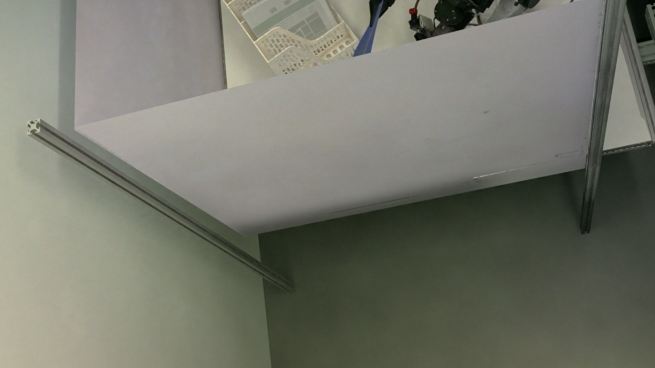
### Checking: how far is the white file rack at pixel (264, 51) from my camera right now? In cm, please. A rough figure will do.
235 centimetres

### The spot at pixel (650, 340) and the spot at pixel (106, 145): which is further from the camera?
The spot at pixel (650, 340)

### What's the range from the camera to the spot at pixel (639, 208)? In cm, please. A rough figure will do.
288 centimetres

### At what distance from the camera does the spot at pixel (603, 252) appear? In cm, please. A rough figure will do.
287 centimetres

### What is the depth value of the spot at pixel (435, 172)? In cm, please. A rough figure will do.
219 centimetres

